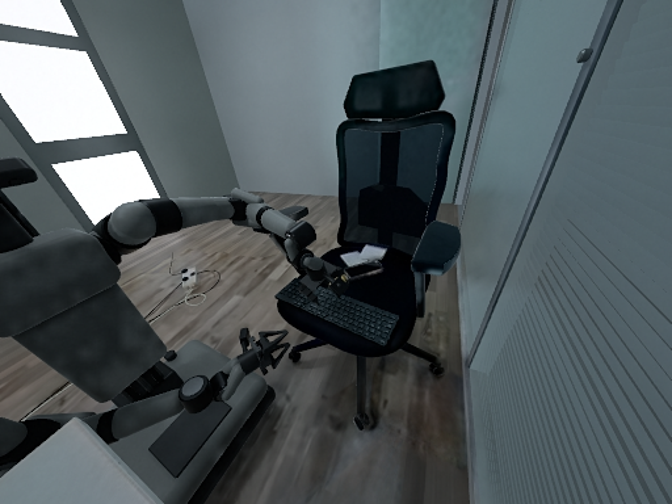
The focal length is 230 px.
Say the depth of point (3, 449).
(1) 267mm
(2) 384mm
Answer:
(2) 384mm
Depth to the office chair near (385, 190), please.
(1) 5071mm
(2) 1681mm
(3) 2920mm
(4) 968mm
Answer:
(4) 968mm
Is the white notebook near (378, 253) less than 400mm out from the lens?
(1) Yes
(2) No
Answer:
(2) No
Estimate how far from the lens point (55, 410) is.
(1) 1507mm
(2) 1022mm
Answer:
(2) 1022mm
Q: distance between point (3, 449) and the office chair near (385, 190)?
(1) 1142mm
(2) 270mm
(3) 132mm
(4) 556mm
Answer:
(1) 1142mm
